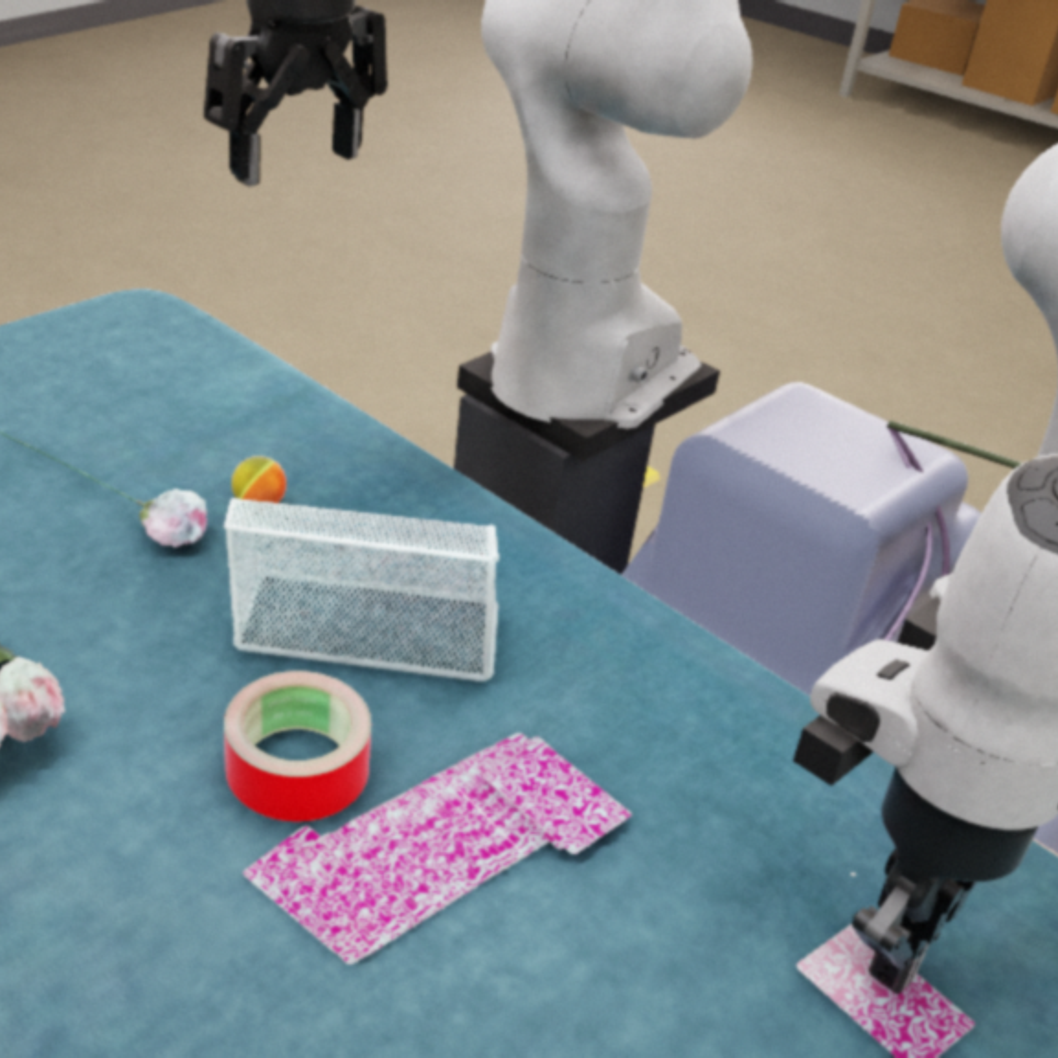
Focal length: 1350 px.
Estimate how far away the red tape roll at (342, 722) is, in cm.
97.5
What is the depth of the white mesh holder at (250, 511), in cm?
98.9
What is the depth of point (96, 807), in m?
0.912
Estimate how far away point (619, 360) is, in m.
1.250
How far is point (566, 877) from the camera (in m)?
0.876
